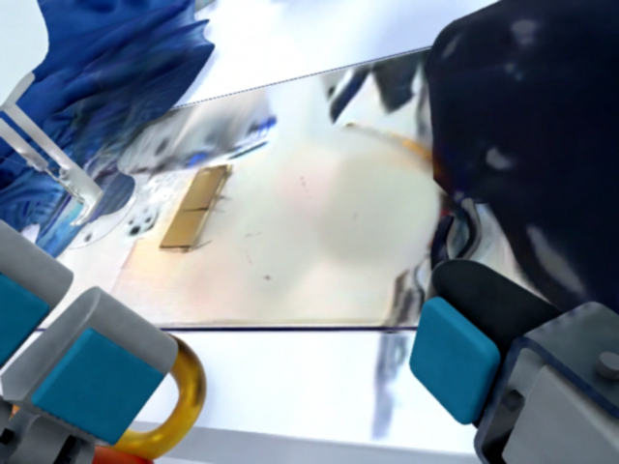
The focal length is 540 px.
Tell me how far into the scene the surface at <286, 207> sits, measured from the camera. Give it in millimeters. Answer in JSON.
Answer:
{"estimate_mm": 267}
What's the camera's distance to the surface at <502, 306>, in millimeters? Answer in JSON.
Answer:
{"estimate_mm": 103}
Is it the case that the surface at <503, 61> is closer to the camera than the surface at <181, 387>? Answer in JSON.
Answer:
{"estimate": false}
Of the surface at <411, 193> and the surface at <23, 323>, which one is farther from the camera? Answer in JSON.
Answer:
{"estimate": "surface at <411, 193>"}
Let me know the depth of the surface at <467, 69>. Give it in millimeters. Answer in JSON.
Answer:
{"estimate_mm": 258}
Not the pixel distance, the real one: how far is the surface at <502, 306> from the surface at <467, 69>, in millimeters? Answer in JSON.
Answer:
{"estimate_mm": 185}
